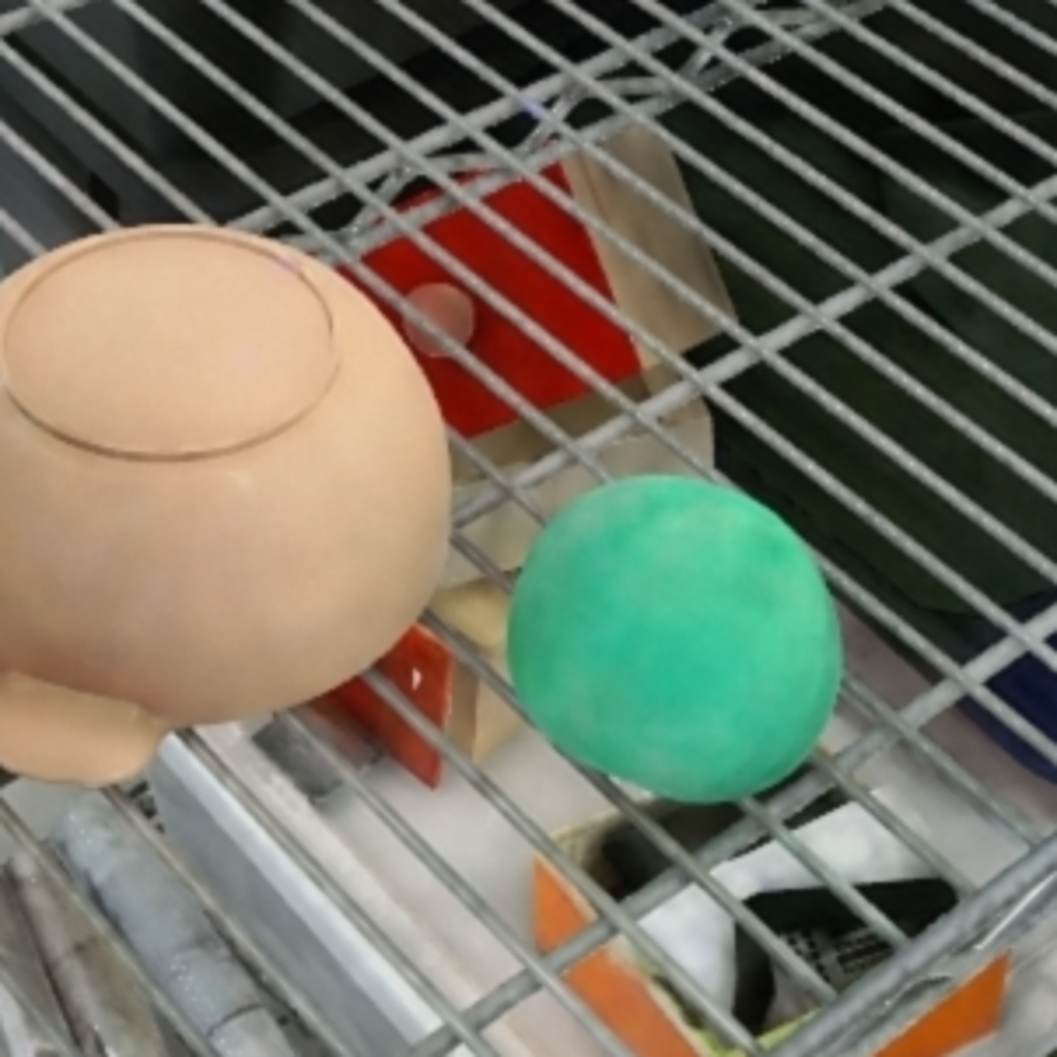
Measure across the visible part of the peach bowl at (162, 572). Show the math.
True span ≈ 11.0 cm
Edges: (88, 238), (248, 717)
Span in pixels = √((248 - 88)² + (717 - 238)²) = 505 px
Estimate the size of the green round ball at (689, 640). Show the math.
True span ≈ 6.6 cm
Edges: (521, 570), (836, 701)
Span in pixels = √((836 - 521)² + (701 - 570)²) = 341 px
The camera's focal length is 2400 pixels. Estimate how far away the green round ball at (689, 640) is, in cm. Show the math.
Depth = focal length · true span / span in pixels = 2400 · 6.6 / 341 = 46.5 cm
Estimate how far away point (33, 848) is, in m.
0.471
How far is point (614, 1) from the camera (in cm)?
139.8
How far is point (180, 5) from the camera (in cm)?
116.9
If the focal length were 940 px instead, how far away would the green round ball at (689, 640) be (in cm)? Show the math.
Depth = focal length · true span / span in pixels = 940 · 6.6 / 341 = 18.2 cm
